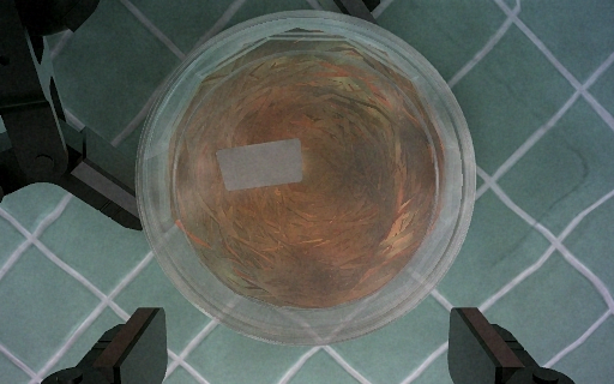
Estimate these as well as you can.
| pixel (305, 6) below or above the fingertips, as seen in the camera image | Above |
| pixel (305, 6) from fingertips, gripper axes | Left 0.001m / up 0.104m / forward 0.047m |
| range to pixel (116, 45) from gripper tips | 0.123m |
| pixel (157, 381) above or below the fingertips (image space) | Below |
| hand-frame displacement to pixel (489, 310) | Right 0.074m / down 0.014m / forward 0.047m |
